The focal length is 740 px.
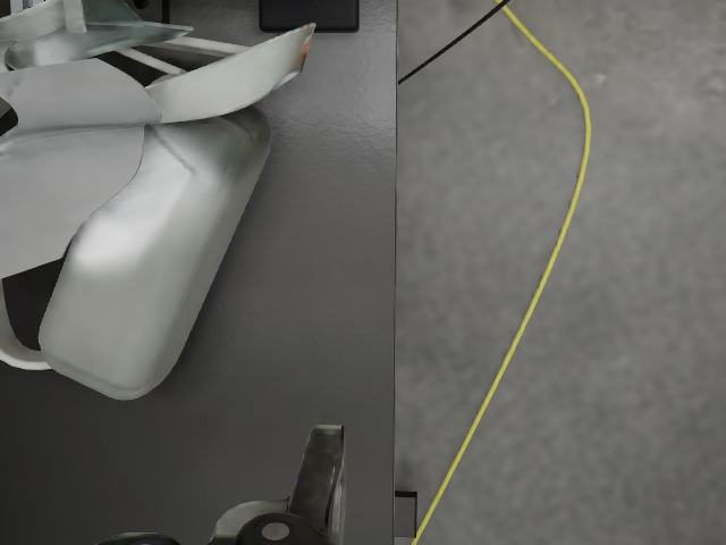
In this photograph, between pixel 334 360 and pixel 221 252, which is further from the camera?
pixel 334 360

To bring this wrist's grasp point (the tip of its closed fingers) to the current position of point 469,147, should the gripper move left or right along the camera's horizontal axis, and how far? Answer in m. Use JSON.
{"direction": "right", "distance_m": 0.136}

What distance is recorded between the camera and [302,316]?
0.46 m

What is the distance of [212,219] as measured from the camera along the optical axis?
387 mm

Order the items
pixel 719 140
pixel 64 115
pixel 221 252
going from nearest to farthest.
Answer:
pixel 64 115 → pixel 221 252 → pixel 719 140

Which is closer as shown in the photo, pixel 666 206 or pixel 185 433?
pixel 185 433

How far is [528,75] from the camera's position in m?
1.20

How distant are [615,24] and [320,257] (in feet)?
3.04

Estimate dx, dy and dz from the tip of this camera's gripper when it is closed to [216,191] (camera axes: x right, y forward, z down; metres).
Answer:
(-0.115, 0.215, -0.080)

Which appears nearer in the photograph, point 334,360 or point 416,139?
point 334,360

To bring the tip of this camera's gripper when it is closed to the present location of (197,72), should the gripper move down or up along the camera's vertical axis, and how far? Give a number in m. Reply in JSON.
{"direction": "up", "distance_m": 0.132}

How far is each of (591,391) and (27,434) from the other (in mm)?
985

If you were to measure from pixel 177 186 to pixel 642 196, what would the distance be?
3.285 feet

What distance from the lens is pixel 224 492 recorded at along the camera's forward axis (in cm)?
47.7

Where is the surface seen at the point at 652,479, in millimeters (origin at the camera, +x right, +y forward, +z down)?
(494, 1264, 353)

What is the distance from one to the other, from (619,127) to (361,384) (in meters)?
0.90

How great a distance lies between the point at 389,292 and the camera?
0.45 m

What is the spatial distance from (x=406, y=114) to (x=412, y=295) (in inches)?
11.93

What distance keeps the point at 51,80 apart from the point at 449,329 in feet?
3.25

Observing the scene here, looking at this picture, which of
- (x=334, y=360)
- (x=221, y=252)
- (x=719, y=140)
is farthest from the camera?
(x=719, y=140)

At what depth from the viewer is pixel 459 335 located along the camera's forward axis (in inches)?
49.69

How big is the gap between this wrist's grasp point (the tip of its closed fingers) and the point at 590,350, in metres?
1.14

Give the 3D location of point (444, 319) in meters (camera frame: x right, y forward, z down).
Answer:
(0.138, 1.261, 0.080)

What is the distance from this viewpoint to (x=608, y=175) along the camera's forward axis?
120.9 cm

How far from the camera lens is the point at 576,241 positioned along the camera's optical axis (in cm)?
122.6

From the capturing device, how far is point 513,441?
1.28 m

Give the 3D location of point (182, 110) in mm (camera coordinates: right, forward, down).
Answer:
(-87, 358, -78)
